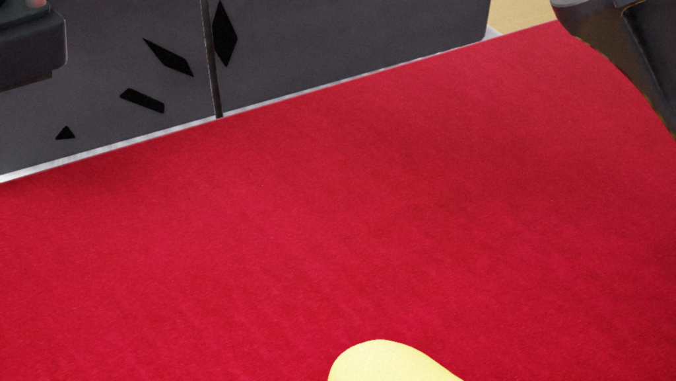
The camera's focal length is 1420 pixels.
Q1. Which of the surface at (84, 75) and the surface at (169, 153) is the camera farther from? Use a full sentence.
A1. Of the surface at (84, 75) and the surface at (169, 153), the camera is farther from the surface at (84, 75).

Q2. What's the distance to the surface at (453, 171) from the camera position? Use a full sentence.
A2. The surface at (453, 171) appears at a camera distance of 63.5 cm.

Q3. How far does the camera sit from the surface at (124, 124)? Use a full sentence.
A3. The distance between the lens and the surface at (124, 124) is 92.9 cm.

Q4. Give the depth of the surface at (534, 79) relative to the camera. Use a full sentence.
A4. The estimated depth of the surface at (534, 79) from the camera is 71.1 cm.

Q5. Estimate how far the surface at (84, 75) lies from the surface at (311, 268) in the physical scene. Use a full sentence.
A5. The vector from the surface at (311, 268) to the surface at (84, 75) has a length of 36.9 cm.

